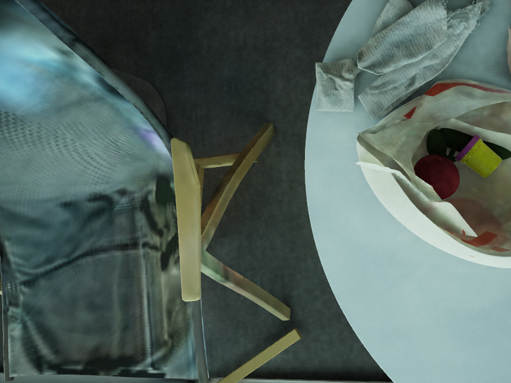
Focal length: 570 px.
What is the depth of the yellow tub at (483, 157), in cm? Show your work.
Real size ≈ 5.6 cm
Edges: (465, 146), (493, 170)
Size in the image = √((493 - 465)² + (170 - 146)²) = 37 px
Depth = focal length · real size / size in the image = 570 · 5.6 / 37 = 86.3 cm
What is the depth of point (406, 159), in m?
0.853
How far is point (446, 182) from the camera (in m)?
0.850
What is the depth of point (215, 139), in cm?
188.9
